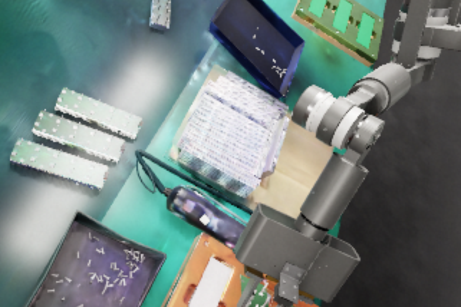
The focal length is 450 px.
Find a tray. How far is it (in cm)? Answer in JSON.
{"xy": [236, 27], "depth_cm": 119.1}
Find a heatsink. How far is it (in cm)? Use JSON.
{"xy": [216, 171], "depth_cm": 88.8}
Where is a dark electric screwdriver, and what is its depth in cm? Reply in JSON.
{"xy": [206, 211], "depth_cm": 80.7}
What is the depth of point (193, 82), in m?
1.036
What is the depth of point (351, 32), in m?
1.334
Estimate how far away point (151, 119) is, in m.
0.937
